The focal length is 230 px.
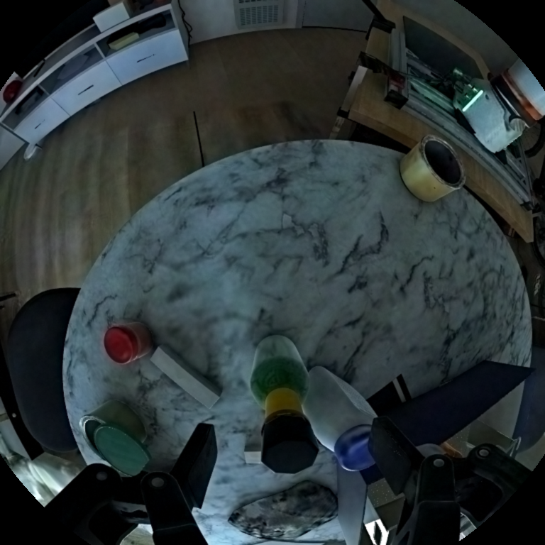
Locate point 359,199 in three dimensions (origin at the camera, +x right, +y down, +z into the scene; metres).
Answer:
(0.114, -0.095, 0.271)

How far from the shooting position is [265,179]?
0.270 metres

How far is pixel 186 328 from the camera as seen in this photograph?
0.254 metres

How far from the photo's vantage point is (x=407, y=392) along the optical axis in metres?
0.252

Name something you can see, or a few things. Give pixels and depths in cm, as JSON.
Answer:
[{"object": "open container", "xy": [433, 181], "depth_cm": 22.2}, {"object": "dark grey mottled slab", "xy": [274, 518], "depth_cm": 20.2}, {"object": "light grey rectangular block", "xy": [186, 374], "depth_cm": 23.3}, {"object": "red lid jar", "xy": [142, 337], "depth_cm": 22.5}]

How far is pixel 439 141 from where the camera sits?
0.720 feet

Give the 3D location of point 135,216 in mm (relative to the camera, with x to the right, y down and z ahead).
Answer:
(-188, -76, 263)

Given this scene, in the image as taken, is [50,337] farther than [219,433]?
Yes

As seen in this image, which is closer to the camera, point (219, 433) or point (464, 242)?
point (219, 433)

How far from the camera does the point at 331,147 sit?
27.6cm

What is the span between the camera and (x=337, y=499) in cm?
23.2

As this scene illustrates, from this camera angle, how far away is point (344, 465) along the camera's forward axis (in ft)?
0.382

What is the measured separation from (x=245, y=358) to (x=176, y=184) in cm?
24.0

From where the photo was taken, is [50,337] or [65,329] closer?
[50,337]

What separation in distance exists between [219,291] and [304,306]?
0.101 metres

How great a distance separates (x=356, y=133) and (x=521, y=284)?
33.15 inches

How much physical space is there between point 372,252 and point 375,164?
0.434 feet

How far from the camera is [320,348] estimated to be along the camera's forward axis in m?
0.256
